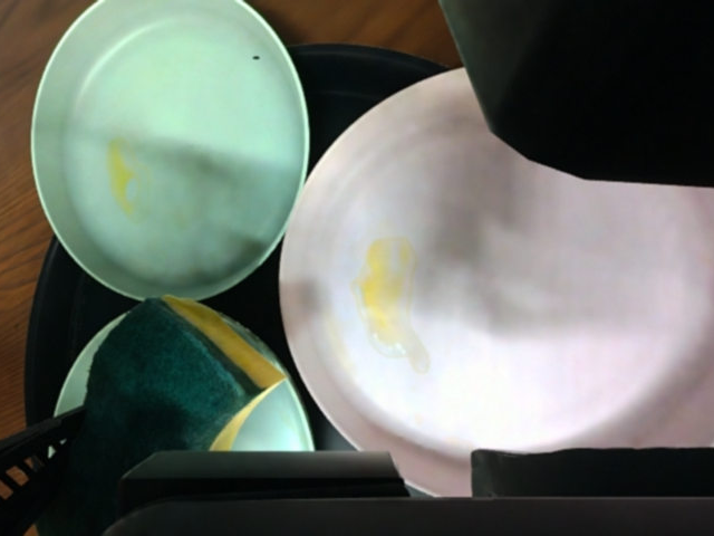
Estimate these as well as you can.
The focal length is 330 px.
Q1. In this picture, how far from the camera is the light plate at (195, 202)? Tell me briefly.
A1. I'd estimate 20.4cm.

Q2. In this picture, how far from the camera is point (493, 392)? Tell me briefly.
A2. I'd estimate 15.3cm.

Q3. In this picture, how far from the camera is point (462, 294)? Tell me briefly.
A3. I'd estimate 16.0cm.

